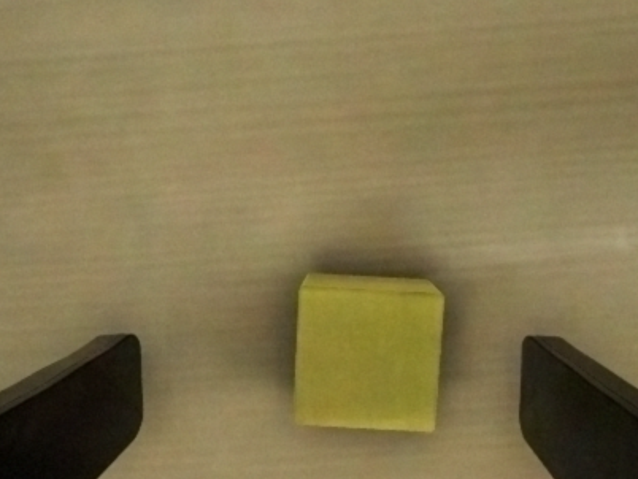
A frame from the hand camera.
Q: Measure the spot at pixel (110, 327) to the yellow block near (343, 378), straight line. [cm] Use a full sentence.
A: The estimated distance from the yellow block near (343, 378) to the spot at pixel (110, 327) is 6.2 cm.
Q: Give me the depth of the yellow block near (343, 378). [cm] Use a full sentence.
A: The scene depth at the yellow block near (343, 378) is 8.9 cm.
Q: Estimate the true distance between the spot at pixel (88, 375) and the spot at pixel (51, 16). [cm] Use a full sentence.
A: A string stretched from the spot at pixel (88, 375) to the spot at pixel (51, 16) would measure 8.6 cm.
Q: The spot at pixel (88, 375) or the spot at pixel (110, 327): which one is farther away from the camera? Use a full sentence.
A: Out of the spot at pixel (88, 375) and the spot at pixel (110, 327), the one further from the camera is the spot at pixel (110, 327).
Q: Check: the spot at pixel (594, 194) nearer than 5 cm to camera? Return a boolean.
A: False
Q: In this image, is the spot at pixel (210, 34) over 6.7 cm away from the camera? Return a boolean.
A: True
